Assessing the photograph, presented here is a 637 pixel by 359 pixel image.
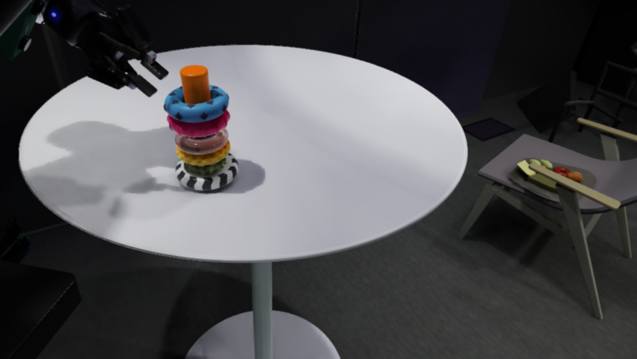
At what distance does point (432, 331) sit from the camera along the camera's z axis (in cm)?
179.5

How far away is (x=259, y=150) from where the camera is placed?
834 mm

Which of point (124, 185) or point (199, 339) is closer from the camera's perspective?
point (124, 185)

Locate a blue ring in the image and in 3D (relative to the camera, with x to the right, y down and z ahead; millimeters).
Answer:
(176, 99), at (-214, -120, 654)

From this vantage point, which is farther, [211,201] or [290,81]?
[290,81]

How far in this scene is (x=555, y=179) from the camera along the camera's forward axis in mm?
1725

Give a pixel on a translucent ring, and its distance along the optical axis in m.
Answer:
(187, 146), 0.674 m

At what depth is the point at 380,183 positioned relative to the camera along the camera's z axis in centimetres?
77.0

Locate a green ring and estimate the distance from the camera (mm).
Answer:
(203, 168), 710 mm

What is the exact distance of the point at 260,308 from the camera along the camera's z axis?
1310 millimetres

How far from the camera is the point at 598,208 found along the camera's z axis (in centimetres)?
172.2

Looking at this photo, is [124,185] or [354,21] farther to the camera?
[354,21]

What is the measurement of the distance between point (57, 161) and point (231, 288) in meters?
1.258

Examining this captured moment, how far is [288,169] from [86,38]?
37.5cm

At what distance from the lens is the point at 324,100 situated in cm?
104.2

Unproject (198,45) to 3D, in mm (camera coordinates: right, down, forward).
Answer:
(-567, -635, 2058)

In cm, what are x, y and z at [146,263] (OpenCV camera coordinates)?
(-79.0, 38.4, 199.6)

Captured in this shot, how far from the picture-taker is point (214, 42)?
6.857ft

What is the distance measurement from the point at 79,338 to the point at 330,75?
139.2 cm

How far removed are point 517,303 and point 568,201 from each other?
52.3 cm
